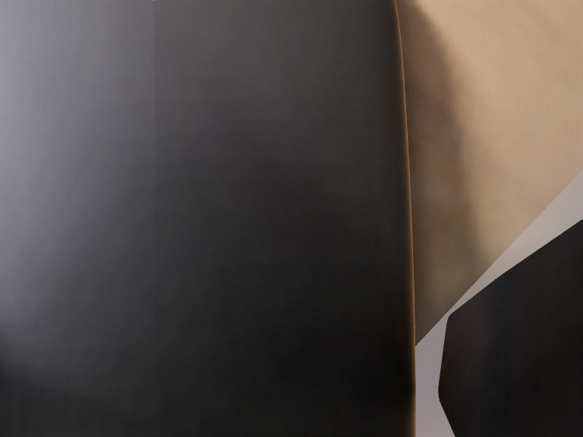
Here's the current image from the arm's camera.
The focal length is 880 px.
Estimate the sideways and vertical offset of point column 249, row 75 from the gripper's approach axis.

Right 1.3 cm / up 3.2 cm.

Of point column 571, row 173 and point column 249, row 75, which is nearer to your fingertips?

Point column 249, row 75.

